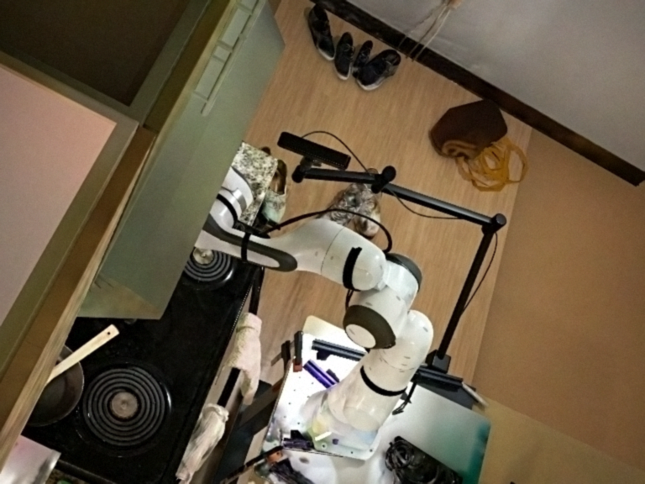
### Give me the width of the stove burner coil at (x=123, y=404), please. Use m. Tell me briefly.
The stove burner coil at (x=123, y=404) is roughly 0.19 m across.

